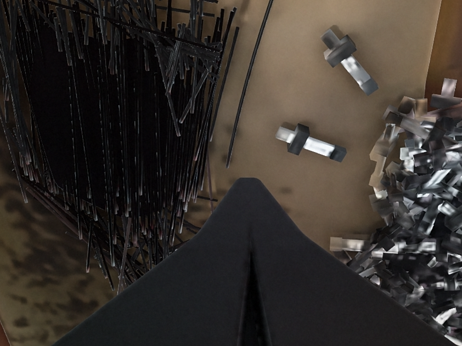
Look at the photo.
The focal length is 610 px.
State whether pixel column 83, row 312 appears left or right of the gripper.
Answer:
left
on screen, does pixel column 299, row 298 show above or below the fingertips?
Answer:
below
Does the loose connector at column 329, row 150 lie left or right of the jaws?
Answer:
right
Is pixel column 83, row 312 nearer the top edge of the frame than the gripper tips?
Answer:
no
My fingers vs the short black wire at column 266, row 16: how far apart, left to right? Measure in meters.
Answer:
right: 0.005
